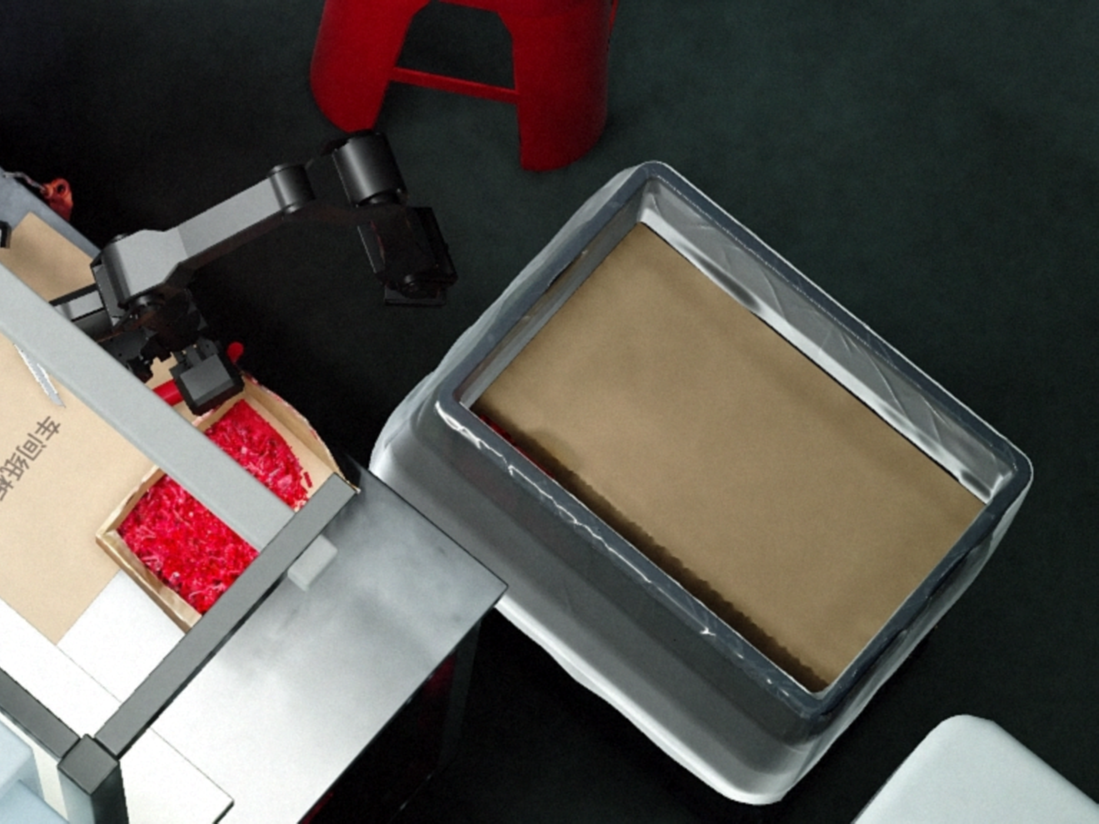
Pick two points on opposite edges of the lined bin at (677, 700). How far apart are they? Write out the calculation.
Actual size ≈ 57.8 cm
Edges: (493, 302), (905, 657)
Size in the image = √((905 − 493)² + (657 − 302)²) = 544 px
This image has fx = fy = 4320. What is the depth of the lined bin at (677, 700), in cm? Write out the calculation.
Depth = focal length × actual size / size in the image = 4320 × 57.8 / 544 = 459.0 cm
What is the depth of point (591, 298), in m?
4.767
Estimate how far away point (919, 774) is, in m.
4.034
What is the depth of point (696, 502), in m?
4.701
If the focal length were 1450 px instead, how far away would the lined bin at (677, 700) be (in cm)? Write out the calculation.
Depth = focal length × actual size / size in the image = 1450 × 57.8 / 544 = 154.1 cm
